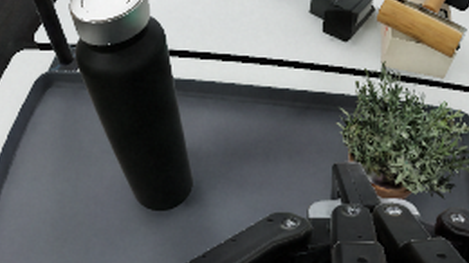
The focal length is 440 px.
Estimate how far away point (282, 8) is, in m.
0.698
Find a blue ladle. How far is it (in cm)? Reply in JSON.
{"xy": [352, 9], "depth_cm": 63.5}
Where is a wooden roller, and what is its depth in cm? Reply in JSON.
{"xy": [446, 42], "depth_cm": 55.6}
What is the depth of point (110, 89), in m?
0.303
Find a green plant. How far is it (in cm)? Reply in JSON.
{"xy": [388, 168], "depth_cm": 40.9}
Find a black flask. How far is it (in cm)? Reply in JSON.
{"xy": [152, 155], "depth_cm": 38.5}
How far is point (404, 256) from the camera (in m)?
0.103
